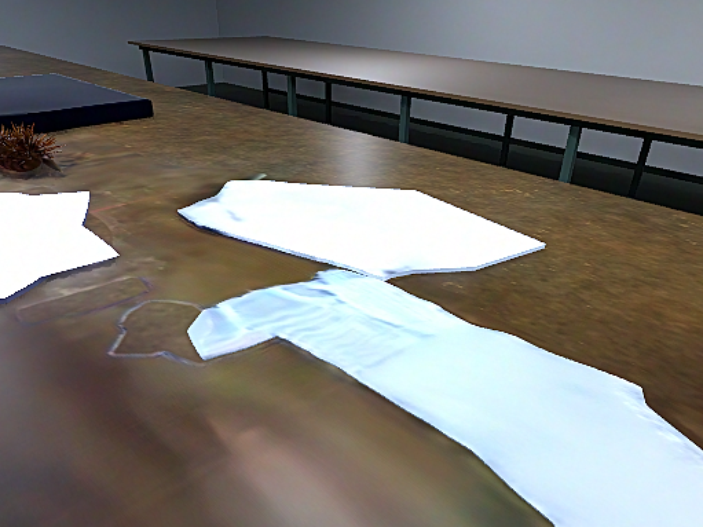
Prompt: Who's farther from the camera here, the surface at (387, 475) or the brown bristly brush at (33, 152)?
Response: brown bristly brush at (33, 152)

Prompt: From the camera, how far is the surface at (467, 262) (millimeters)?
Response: 1081

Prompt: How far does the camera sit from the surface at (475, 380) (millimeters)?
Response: 745

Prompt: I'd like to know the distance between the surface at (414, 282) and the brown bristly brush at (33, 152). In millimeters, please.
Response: 1221

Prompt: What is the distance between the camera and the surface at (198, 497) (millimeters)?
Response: 571

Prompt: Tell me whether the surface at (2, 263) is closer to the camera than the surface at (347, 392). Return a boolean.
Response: false

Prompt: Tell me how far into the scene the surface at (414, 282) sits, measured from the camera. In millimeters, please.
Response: 1017

